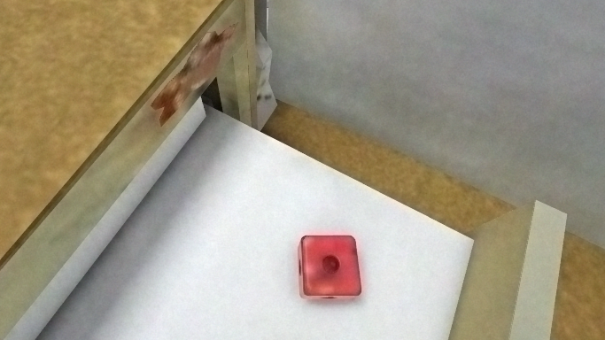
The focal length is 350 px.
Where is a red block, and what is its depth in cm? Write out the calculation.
Pixel: (337, 260)
Endpoints: (329, 235), (329, 299)
Size in pixels = 299 − 235 = 64 px
Real size ≈ 4.0 cm
Depth = focal length × real size / size in pixels = 350 × 4.0 / 64 = 21.9 cm
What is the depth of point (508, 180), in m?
0.33
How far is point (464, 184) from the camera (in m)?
0.37
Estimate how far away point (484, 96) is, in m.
0.26
